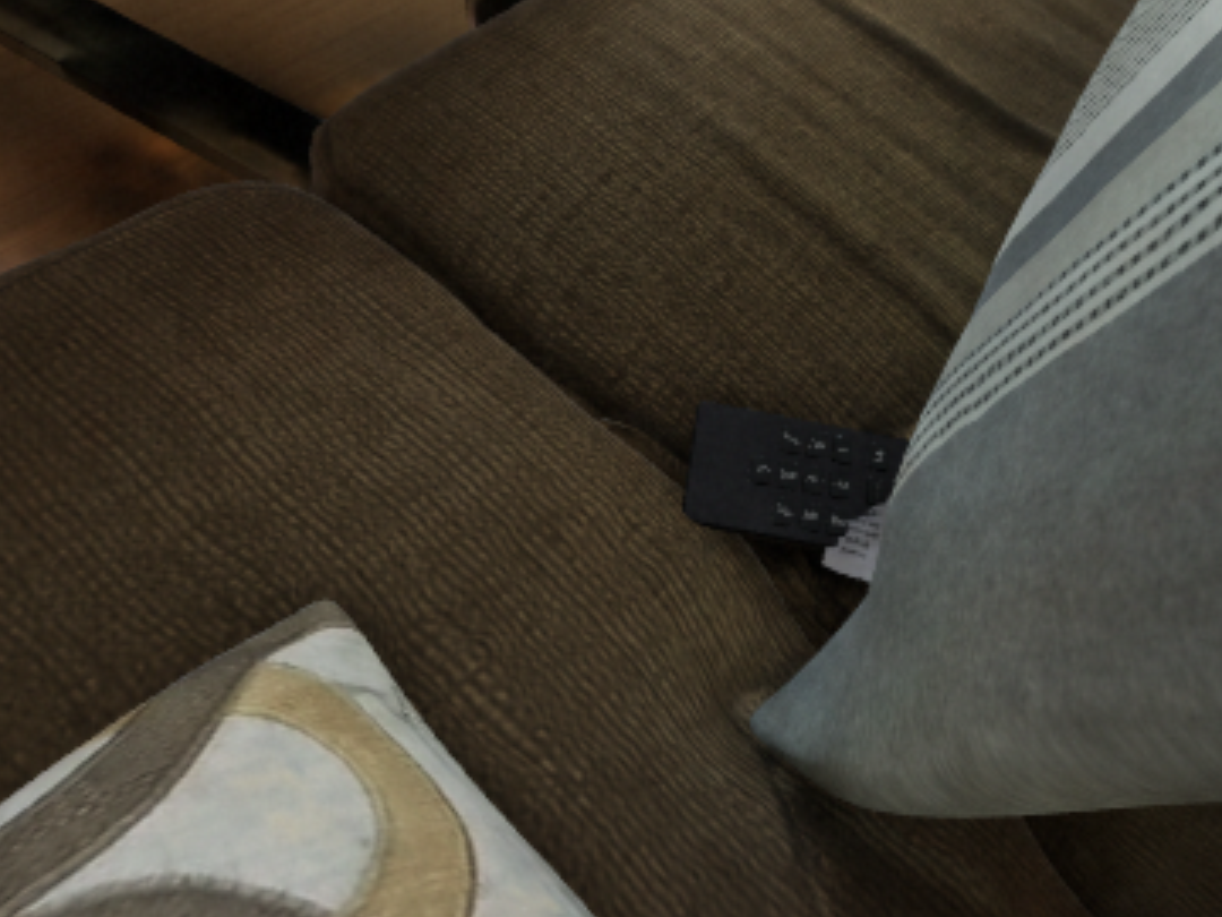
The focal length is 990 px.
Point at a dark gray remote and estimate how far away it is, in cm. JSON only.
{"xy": [779, 500], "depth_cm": 33.8}
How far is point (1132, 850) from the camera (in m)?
0.301
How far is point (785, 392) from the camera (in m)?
0.380
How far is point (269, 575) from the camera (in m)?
0.286
